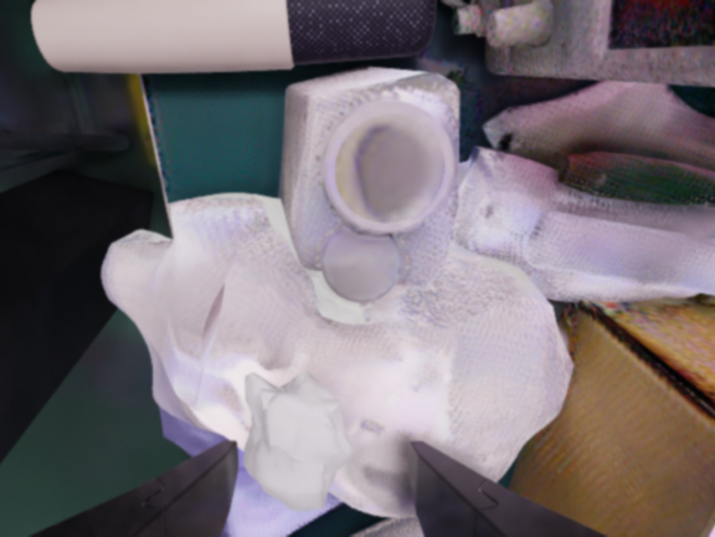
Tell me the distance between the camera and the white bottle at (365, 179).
14.8 centimeters.

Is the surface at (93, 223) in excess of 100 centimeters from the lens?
No.

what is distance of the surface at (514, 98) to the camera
21.9 centimeters.

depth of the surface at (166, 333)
18.3 centimeters.

